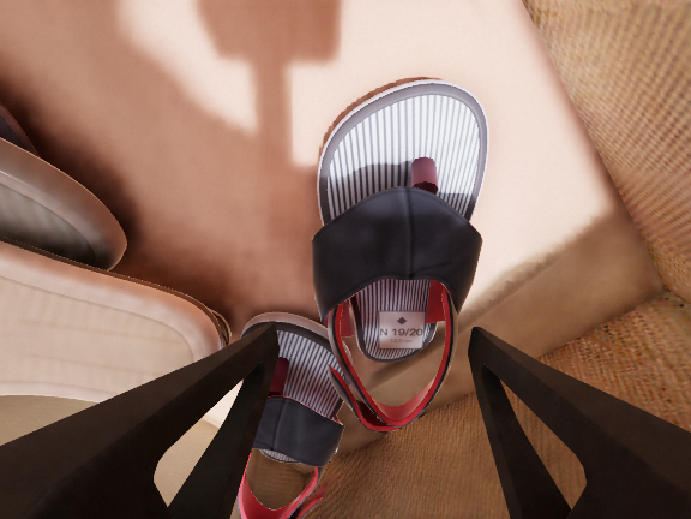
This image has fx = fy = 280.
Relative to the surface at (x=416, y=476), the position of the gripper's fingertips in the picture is higher.
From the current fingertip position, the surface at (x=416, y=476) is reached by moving 25 mm right, 114 mm down and 8 mm forward.
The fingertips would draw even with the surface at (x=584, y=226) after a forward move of 34 mm.
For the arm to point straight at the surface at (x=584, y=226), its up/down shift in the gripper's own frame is 36 mm up.
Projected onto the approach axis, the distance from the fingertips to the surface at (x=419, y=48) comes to 32 mm.
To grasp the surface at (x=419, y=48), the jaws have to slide right.
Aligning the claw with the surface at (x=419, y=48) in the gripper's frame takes 16 mm right and 102 mm up.
